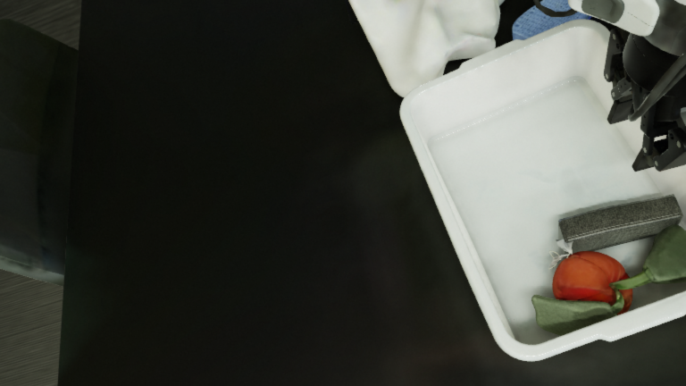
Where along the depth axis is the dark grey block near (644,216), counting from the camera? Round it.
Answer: Around 0.64 m.
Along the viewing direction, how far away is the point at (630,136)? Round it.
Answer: Around 0.71 m.
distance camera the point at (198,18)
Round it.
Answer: Around 1.07 m.
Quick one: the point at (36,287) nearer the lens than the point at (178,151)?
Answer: No.
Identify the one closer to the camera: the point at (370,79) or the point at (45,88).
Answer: The point at (370,79).
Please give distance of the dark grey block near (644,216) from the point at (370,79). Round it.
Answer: Around 0.44 m.
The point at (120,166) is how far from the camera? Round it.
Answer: Around 0.97 m.
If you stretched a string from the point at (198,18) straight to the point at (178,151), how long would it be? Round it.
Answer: Around 0.28 m.
